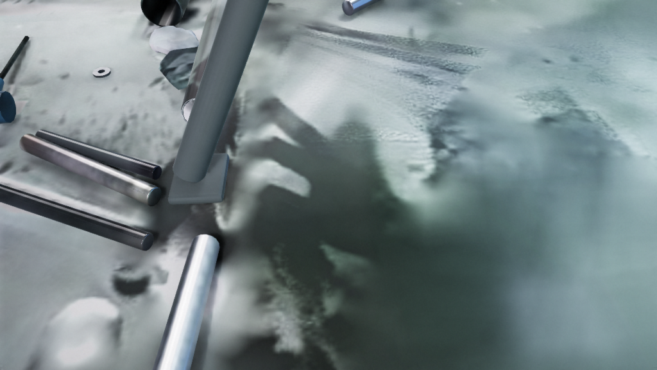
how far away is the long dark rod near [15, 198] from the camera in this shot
34.4 cm or so.
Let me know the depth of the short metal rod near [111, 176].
Close to 35.3 cm.
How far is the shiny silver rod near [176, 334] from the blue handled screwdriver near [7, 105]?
25.1 cm or so.
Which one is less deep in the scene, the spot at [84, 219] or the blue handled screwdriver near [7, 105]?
That's the spot at [84, 219].
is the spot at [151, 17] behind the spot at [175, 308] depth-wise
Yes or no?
Yes.
